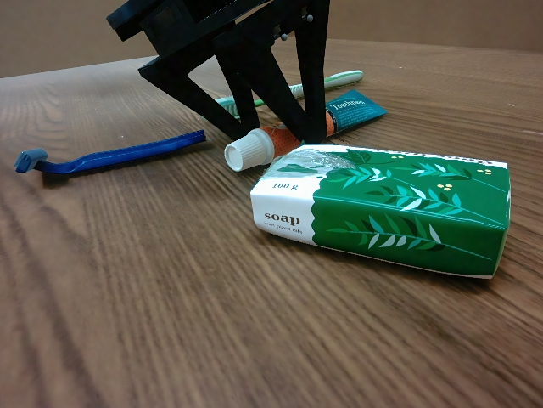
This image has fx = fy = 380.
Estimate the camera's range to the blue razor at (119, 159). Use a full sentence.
The range from the camera to the blue razor at (119, 159) is 0.243m.
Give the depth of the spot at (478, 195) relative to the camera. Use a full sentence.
The camera is separated from the spot at (478, 195) by 0.122m.
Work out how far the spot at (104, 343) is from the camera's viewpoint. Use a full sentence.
The spot at (104, 343) sits 0.116m from the camera.
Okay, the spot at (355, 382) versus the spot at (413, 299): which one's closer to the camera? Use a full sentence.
Between the spot at (355, 382) and the spot at (413, 299), the one more in the foreground is the spot at (355, 382).
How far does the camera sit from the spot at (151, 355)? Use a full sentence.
The range from the camera to the spot at (151, 355) is 0.111m.
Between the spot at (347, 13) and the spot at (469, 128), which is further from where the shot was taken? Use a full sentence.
Comparing how far the spot at (469, 128) and the spot at (347, 13) are from the camera, the farther is the spot at (347, 13).
